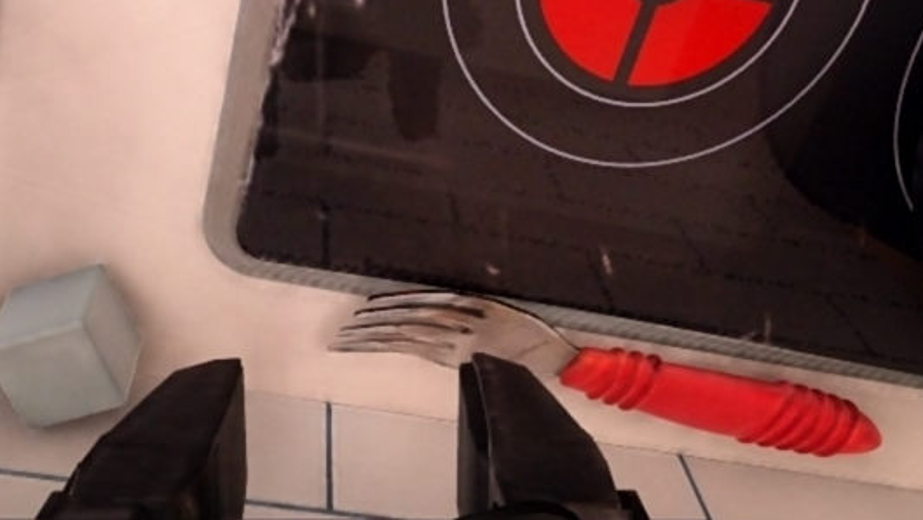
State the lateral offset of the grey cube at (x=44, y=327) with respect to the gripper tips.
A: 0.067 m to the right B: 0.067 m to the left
B
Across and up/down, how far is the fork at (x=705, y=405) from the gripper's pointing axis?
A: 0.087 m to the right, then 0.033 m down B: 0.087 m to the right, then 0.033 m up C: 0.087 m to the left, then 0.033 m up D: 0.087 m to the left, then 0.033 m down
A
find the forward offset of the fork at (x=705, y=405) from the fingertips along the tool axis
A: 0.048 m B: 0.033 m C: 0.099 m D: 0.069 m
D
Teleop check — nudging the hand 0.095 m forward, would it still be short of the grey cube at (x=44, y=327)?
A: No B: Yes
A
